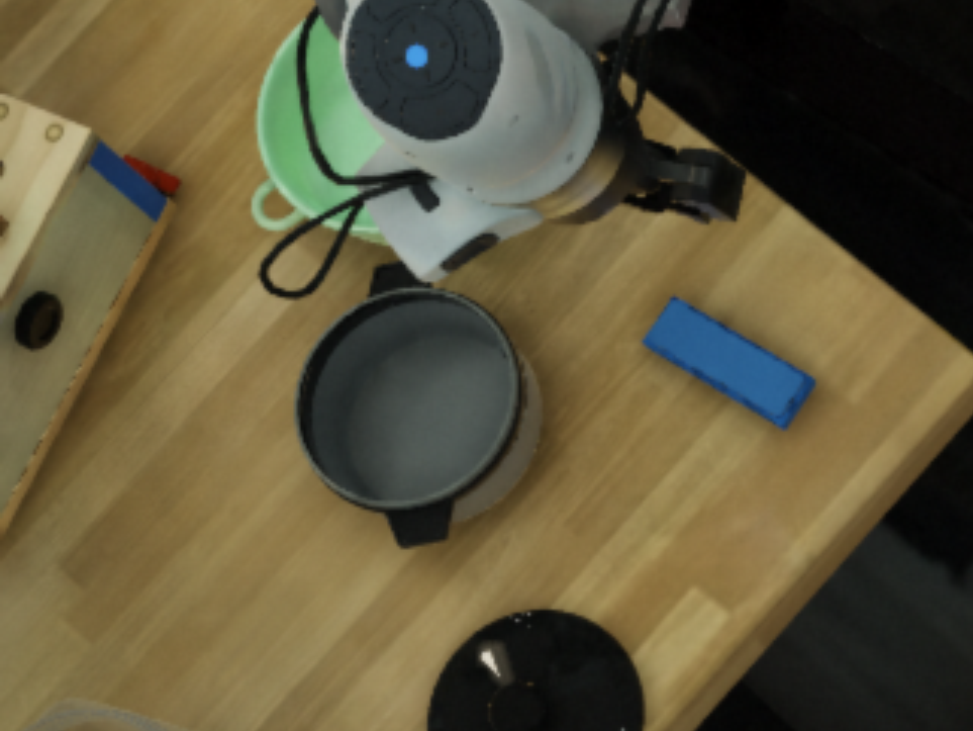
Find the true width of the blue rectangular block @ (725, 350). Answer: 0.03 m or so.
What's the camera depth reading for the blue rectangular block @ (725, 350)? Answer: 1.67 m, roughly.
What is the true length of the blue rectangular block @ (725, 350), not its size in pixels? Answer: Roughly 0.10 m.
